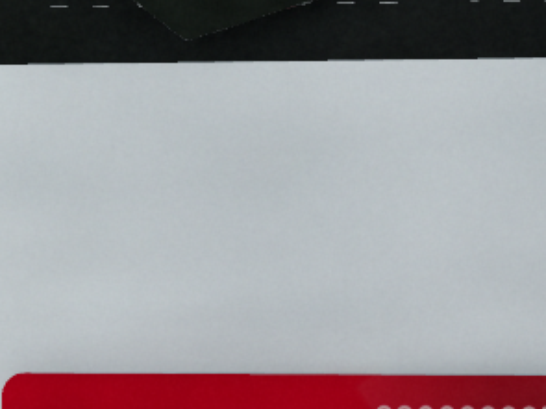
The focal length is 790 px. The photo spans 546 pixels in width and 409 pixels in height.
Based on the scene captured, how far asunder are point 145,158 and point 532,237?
1.74 inches

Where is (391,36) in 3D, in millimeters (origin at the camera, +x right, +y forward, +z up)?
(11, 73, 16)

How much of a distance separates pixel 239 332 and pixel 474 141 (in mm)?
40

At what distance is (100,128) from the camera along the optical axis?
0.267 ft

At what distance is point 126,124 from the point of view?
8.1 cm

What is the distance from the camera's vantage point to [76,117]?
81 mm

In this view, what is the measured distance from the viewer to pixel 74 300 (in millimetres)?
99

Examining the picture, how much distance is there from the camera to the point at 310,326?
100mm

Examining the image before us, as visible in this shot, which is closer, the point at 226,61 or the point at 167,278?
the point at 226,61

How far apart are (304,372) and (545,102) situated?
0.05 metres

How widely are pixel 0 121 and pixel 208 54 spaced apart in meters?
0.02

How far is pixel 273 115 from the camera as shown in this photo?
79mm

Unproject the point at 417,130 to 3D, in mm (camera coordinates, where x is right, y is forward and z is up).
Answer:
(15, 80, 8)

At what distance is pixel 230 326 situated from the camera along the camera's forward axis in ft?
0.33

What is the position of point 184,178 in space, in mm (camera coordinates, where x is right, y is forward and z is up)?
(-9, 85, 3)

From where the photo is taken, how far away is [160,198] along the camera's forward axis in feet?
0.29

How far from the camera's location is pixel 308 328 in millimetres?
100

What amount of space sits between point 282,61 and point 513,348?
0.05 m

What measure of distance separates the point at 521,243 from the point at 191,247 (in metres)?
0.04
